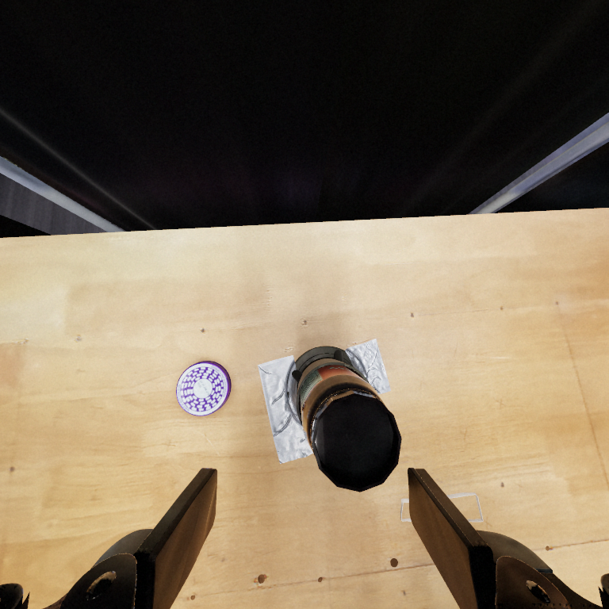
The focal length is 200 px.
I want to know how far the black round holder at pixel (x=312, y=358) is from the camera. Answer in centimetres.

26.4

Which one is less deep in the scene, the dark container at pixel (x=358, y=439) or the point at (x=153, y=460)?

dark container at pixel (x=358, y=439)

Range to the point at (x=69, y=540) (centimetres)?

23.1

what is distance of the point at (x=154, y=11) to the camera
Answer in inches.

9.7

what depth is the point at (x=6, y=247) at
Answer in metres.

0.275

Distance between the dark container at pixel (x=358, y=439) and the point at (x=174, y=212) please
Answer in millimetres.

818

